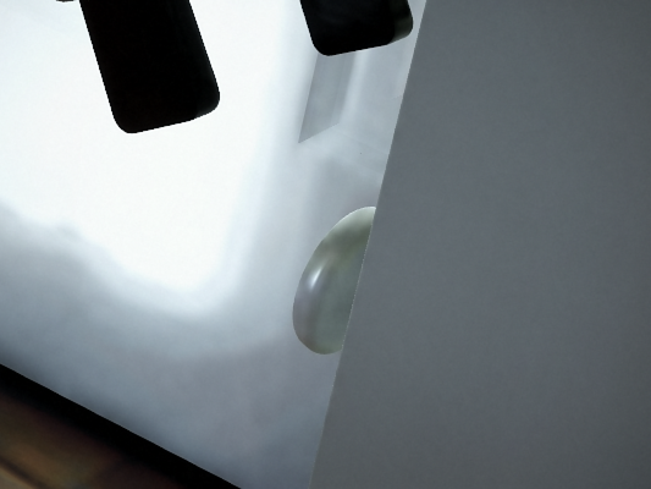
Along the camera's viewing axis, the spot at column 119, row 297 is 127.6 cm out.
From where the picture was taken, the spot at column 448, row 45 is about 50.9 cm away.
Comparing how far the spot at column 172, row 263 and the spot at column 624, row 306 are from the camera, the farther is the spot at column 172, row 263.
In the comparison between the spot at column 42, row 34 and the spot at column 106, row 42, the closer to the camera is the spot at column 106, row 42.
